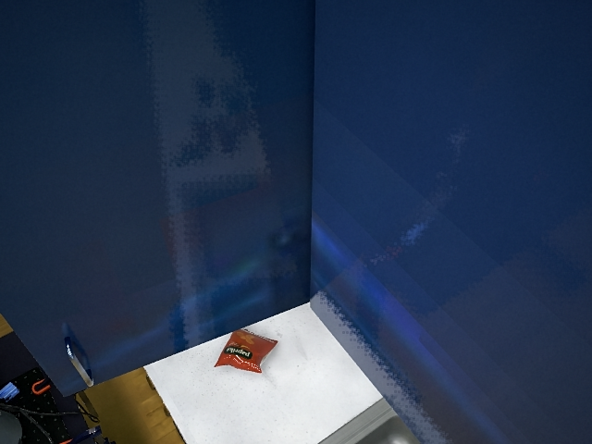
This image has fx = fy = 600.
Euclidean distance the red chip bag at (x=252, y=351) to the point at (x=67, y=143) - 102 cm.
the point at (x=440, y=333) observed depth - 68 cm.
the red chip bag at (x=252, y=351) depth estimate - 153 cm.
